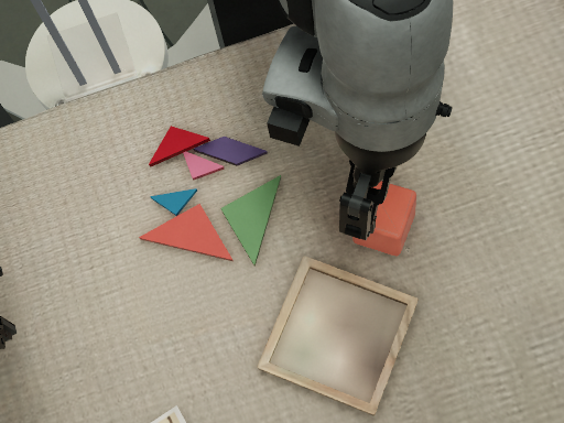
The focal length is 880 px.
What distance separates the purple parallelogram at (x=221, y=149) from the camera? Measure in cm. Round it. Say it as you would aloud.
Ninety-four centimetres.
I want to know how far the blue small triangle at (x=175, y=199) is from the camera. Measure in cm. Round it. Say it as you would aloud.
Ninety-two centimetres.
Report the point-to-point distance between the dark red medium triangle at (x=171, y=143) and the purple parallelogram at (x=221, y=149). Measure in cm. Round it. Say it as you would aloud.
Six centimetres.
